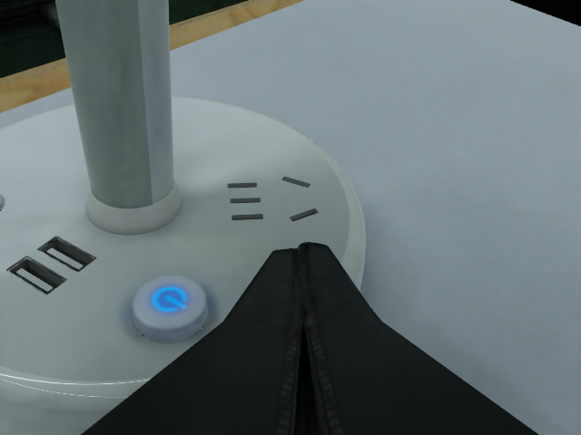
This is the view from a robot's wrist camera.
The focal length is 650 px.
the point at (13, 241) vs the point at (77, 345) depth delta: 22 mm
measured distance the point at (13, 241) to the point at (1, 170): 30 mm
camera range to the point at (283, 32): 306 mm
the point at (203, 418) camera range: 53 mm
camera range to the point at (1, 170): 174 mm
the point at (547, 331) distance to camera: 175 mm
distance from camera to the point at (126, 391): 124 mm
